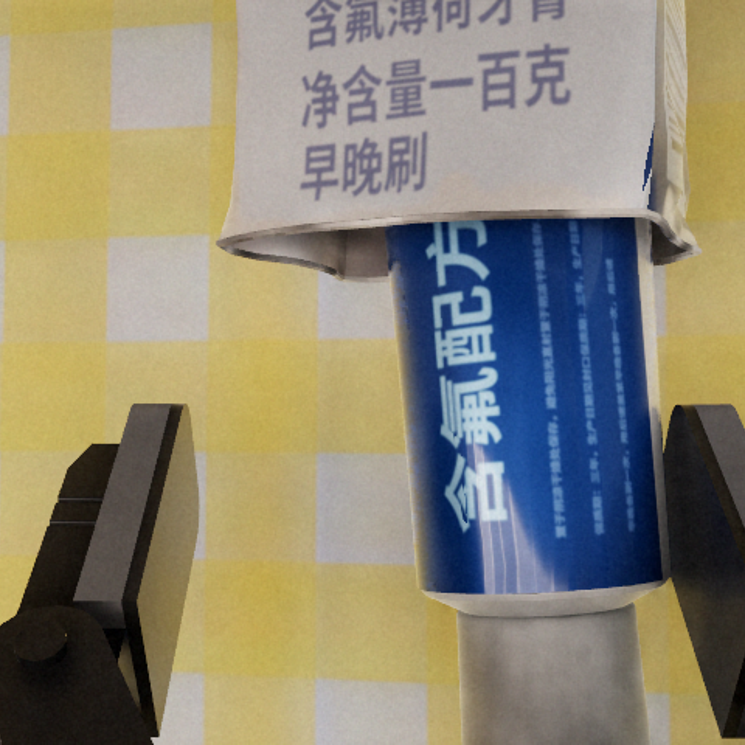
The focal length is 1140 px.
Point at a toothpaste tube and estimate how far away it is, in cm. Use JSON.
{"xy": [531, 367], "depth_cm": 13.7}
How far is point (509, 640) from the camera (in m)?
0.14
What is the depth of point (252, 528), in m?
0.28
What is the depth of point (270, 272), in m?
0.28
